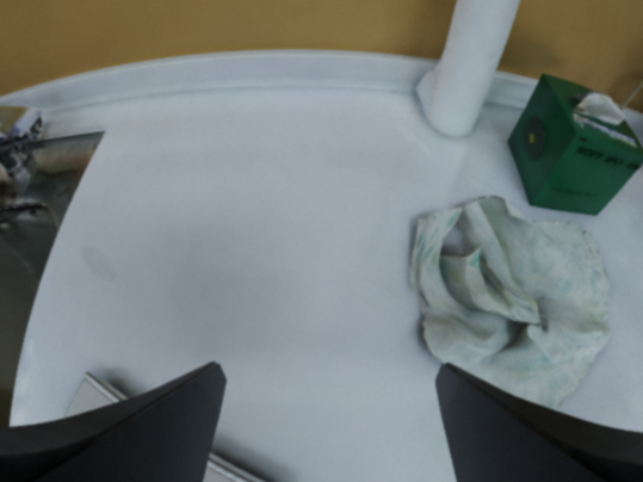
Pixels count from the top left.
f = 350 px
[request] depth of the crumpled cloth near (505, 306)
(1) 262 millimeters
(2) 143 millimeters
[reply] (1)
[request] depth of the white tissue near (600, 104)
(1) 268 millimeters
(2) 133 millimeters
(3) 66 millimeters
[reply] (1)
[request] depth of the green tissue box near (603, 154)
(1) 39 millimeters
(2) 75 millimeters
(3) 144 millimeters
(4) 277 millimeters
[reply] (4)
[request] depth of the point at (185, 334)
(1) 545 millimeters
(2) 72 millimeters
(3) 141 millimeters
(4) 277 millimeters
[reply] (4)
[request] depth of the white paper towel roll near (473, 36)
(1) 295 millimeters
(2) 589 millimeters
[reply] (1)
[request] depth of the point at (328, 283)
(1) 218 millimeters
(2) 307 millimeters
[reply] (2)
